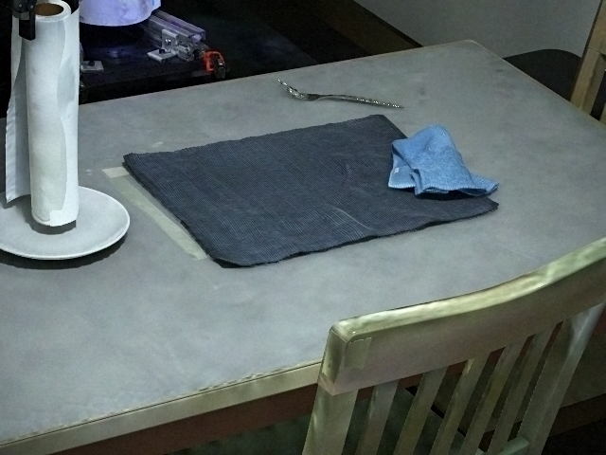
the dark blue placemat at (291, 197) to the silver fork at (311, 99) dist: 0.3m
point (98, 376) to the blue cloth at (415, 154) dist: 0.7m
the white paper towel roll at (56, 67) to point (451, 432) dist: 0.7m
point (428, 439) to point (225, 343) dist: 0.5m
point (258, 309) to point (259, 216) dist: 0.2m
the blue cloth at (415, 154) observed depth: 2.3m
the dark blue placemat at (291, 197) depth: 2.3m
